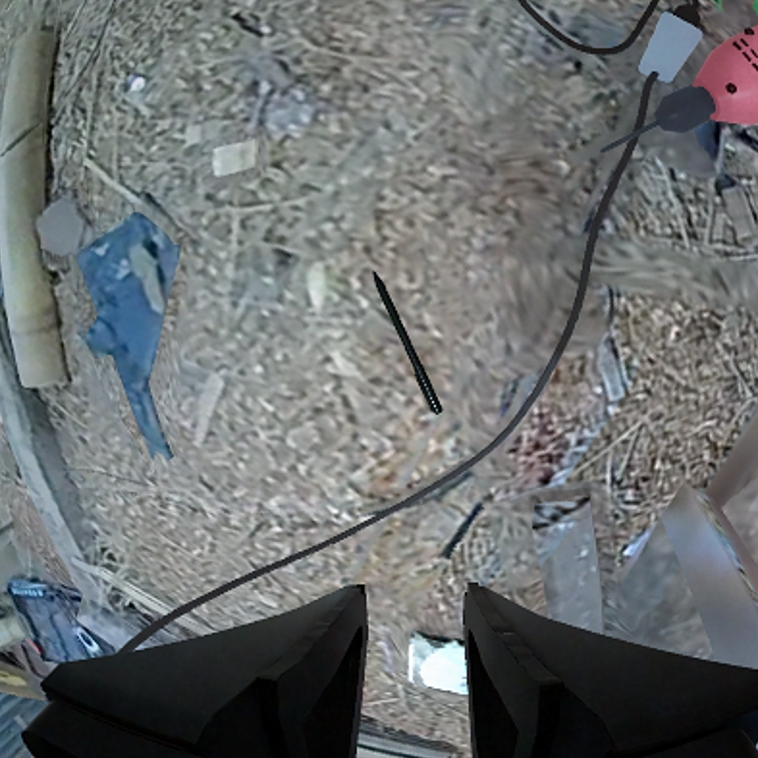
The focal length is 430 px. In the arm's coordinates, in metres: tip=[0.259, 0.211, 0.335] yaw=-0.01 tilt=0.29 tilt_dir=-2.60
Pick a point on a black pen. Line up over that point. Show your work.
Black pen: pixel (419, 373)
Spot straight below the gripper: (500, 369)
Offset right in the image ~ -0.067 m
Offset up in the image ~ -0.006 m
Image right, in the arm's axes = (cos(yaw), sin(yaw)) = (cos(-0.01), sin(-0.01)) = (1.000, -0.010)
Image up, in the arm's axes = (-sin(yaw), cos(yaw)) = (0.010, 1.000)
Move = offset right * image right + offset up * image up = -0.067 * (1.000, -0.010) + (-0.006) * (0.010, 1.000) = (-0.067, -0.005) m
New position = tip + move = (0.259, 0.211) + (-0.067, -0.005) = (0.192, 0.206) m
Length of the move = sqrt((-0.067)**2 + (-0.005)**2) = 0.067 m
Already lined up (within 0.02 m)? 0.067 >= 0.02, so no
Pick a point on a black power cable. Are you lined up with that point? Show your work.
Black power cable: pixel (132, 643)
Spot straight below the gripper: (500, 369)
Offset right in the image ~ -0.183 m
Offset up in the image ~ -0.121 m
Image right, in the arm's axes = (cos(yaw), sin(yaw)) = (cos(-0.01), sin(-0.01)) = (1.000, -0.010)
Image up, in the arm's axes = (-sin(yaw), cos(yaw)) = (0.010, 1.000)
Move = offset right * image right + offset up * image up = -0.183 * (1.000, -0.010) + (-0.121) * (0.010, 1.000) = (-0.184, -0.119) m
New position = tip + move = (0.259, 0.211) + (-0.184, -0.119) = (0.075, 0.092) m
Length of the move = sqrt((-0.184)**2 + (-0.119)**2) = 0.219 m
Lined up (within 0.02 m)? 0.219 >= 0.02, so no
